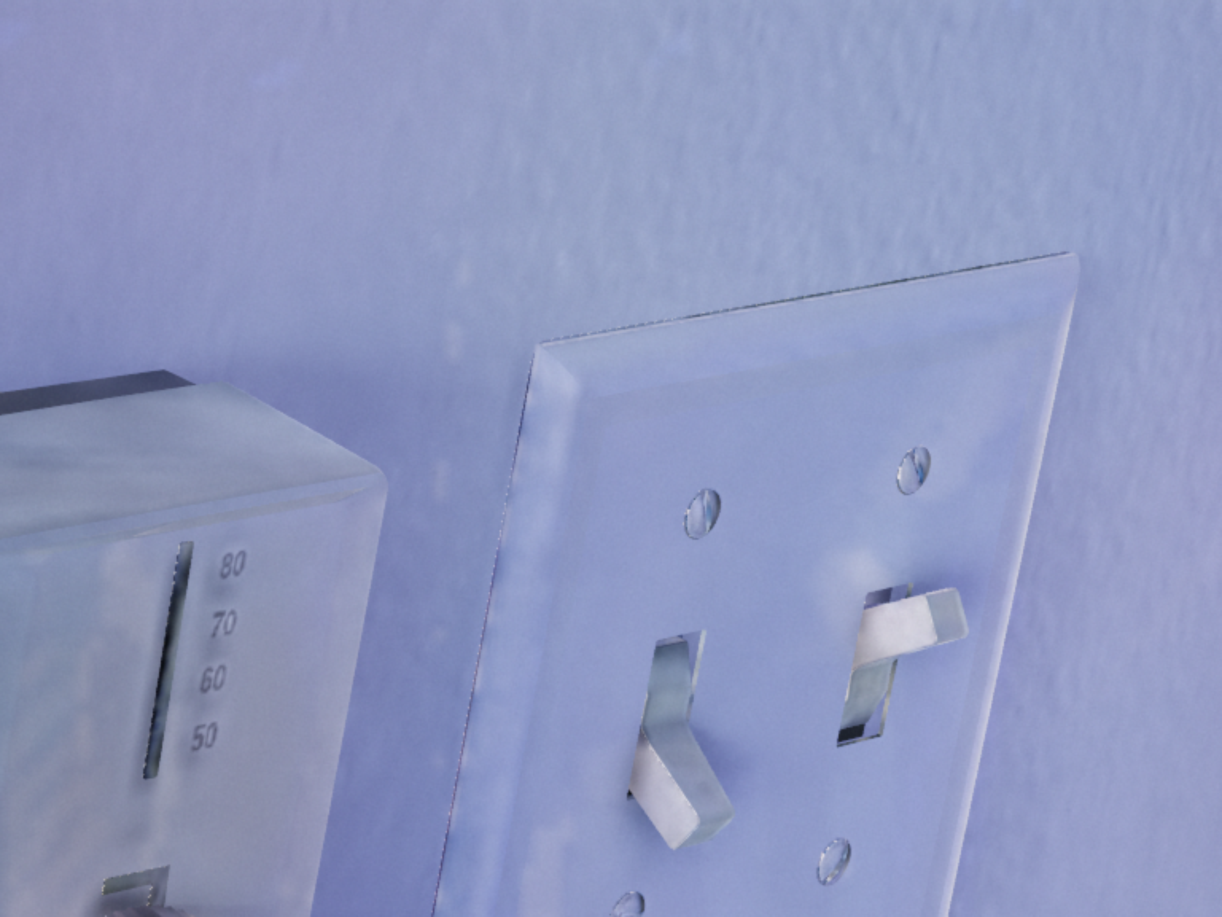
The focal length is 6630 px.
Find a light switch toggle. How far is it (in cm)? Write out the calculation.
Position in the image: (691, 799)
Edges: (649, 683), (694, 845)
Apparent size = sqrt((694 - 649)**2 + (845 - 683)**2) = 168 px
True size ~ 2.3 cm
Depth = focal length * true size / apparent size = 6630 * 2.3 / 168 = 90.8 cm
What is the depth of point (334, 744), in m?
0.798
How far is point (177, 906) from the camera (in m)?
0.784
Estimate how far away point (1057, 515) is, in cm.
97.5
